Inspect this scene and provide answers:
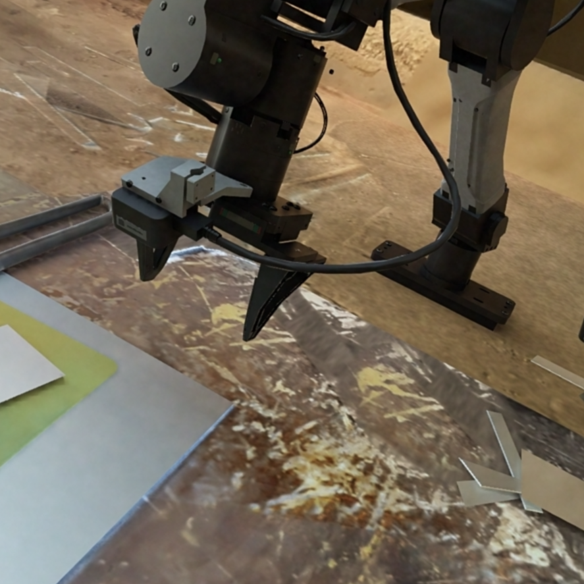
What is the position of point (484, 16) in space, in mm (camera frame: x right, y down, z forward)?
(172, -246, 577)

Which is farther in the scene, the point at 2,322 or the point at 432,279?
the point at 432,279

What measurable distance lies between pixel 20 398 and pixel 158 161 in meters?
0.210

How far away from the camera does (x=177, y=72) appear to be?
0.364 metres

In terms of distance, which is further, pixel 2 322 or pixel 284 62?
pixel 2 322

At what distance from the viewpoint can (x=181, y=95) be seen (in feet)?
1.442

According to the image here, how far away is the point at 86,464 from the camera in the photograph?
448mm

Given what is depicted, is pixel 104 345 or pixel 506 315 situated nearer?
pixel 104 345

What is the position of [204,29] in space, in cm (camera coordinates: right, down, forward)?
(-4.7, -14.2, 35.0)

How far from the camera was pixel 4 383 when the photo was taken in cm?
48.3

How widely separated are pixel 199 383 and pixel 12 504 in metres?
0.189

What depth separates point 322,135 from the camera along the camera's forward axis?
19.59 inches

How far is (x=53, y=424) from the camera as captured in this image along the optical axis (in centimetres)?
47.0

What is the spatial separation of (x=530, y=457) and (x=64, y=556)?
0.417 meters

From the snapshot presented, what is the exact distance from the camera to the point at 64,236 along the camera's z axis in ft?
2.217

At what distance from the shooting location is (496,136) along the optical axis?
27.34 inches

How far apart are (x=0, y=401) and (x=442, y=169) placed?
1.154ft
